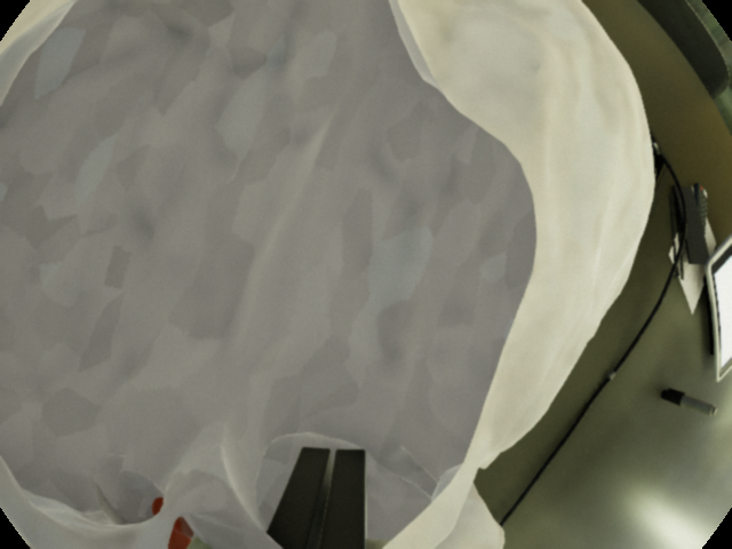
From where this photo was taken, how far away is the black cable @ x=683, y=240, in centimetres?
Close to 24.2 cm.
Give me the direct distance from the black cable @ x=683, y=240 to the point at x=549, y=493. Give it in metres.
About 0.405 m.
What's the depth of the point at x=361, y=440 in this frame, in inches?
Its depth is about 2.4 in.
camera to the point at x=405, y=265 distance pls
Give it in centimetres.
Roughly 6.6 cm.
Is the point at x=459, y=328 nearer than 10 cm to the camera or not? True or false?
True
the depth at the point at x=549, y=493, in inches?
Somewhere near 11.5 in.
